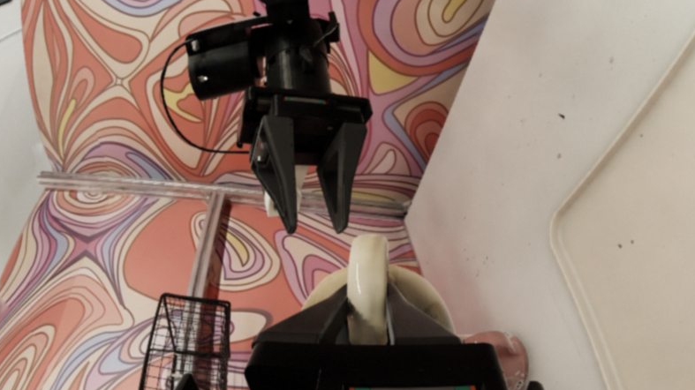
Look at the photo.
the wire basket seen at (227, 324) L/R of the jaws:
Left.
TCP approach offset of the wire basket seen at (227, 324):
18.0 centimetres.
